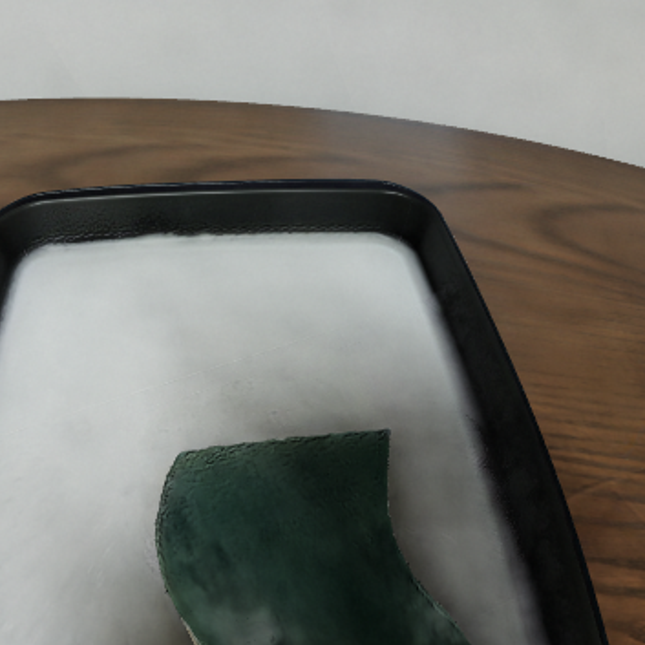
<question>How far would I have to move to get from point 459,539 to the green sponge at pixel 240,545 in a straight line?
(1) 68 millimetres
(2) 36 millimetres</question>
<answer>1</answer>
<question>Please tell me the depth of point 459,539 as seen from the camera.
(1) 256 millimetres
(2) 174 millimetres</question>
<answer>2</answer>
<question>Camera distance of the green sponge at pixel 240,545?
(1) 148 millimetres
(2) 680 millimetres
(3) 317 millimetres
(4) 1458 millimetres</question>
<answer>1</answer>
